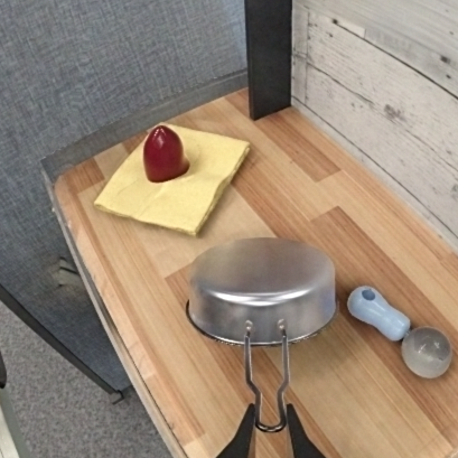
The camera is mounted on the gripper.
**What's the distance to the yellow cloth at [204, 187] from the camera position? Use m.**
The depth is 0.344 m.

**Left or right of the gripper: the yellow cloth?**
It's left for the yellow cloth.

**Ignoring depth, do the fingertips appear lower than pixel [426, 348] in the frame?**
Yes.

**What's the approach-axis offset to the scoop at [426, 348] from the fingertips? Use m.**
About 0.074 m, forward only.

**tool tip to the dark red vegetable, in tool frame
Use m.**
Shift 0.087 m to the left, 0.125 m up and 0.178 m forward.

